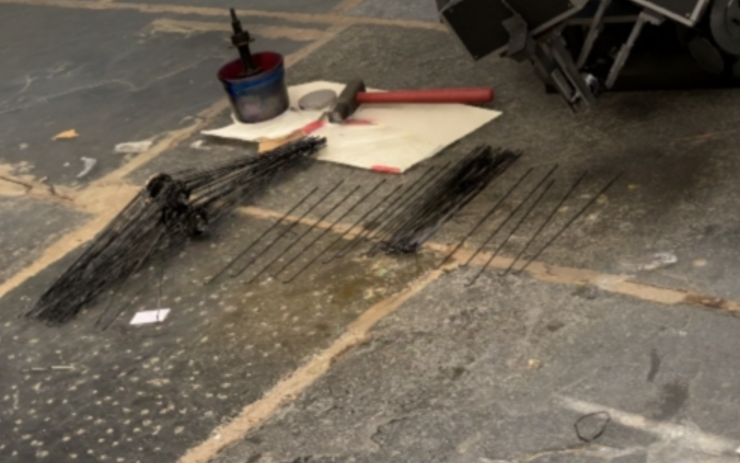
How far away does the spot at column 380, row 112 sit from the point where this was shot?
(A) 3.6 feet (B) 2.4 feet (C) 8.1 feet (D) 5.4 feet
-> C
What's the z-distance of the spot at column 674, row 328 from the camera?
(A) 5.9 feet (B) 12.3 feet (C) 2.8 feet
-> A
Work out how far the black spokes at column 184, row 223 is from the camera's viewpoint.
(A) 12.1 feet (B) 7.3 feet
-> B
